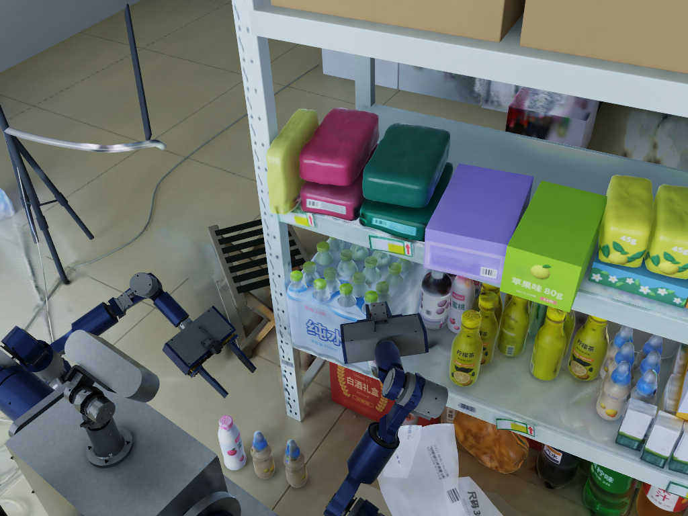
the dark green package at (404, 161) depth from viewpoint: 1.36 meters
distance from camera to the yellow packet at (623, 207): 1.20 meters
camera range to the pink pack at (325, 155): 1.37 meters
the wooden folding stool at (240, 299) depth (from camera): 1.95 meters
